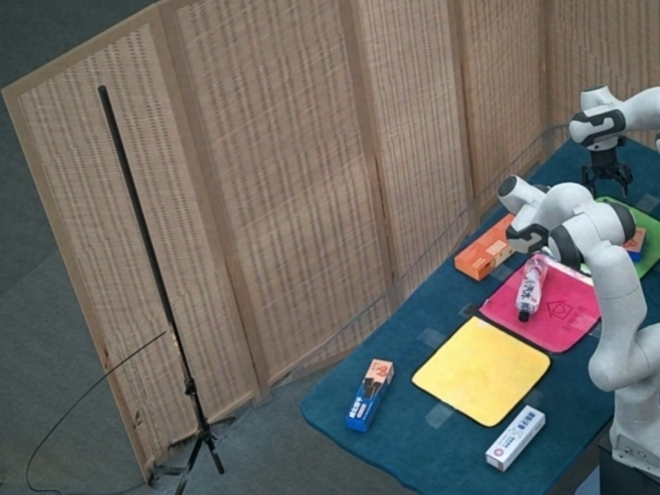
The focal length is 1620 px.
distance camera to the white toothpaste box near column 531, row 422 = 14.0 feet
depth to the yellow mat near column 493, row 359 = 14.7 feet
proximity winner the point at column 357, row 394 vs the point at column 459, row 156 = The point at column 357, row 394
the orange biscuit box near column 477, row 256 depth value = 15.4 feet
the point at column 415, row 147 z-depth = 16.9 feet
